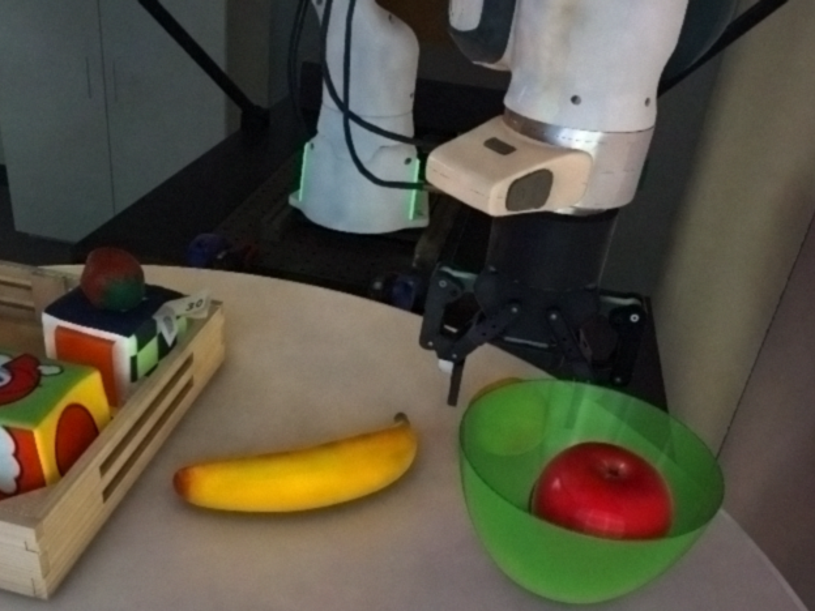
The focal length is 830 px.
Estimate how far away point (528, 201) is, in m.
0.463
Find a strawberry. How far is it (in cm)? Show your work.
Position in the image: (118, 283)
Endpoints: (81, 278), (144, 278)
Size in pixels = 144 - 81 = 63 px
Actual size: about 4.3 cm
Distance from the camera = focal length * actual size / size in pixels = 830 * 4.3 / 63 = 56.7 cm
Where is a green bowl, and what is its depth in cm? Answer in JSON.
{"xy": [534, 409], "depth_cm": 55.6}
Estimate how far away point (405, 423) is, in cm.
59.7
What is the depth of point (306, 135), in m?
1.150
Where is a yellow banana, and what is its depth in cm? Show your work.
Position in the image: (286, 477)
Endpoints: (191, 502), (416, 445)
Size in pixels = sqrt((416 - 191)^2 + (502 - 445)^2) = 232 px
Actual size: about 15.8 cm
Distance from the camera = focal length * actual size / size in pixels = 830 * 15.8 / 232 = 56.5 cm
